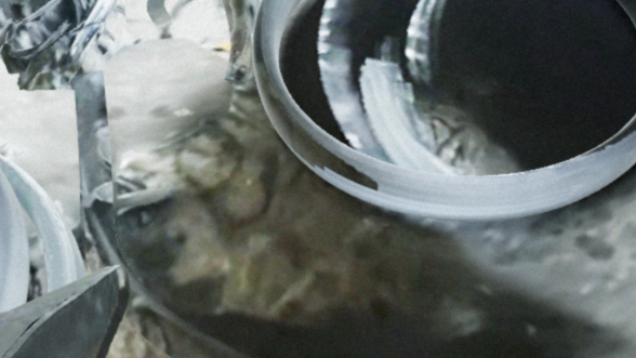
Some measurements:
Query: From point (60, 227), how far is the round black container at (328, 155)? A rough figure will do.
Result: 6in.
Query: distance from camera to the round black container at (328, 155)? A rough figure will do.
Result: 15in.
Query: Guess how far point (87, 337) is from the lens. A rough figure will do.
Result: 4in.
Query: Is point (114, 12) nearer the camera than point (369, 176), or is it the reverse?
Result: Point (369, 176).
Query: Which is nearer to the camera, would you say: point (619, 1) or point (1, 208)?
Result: Point (1, 208).
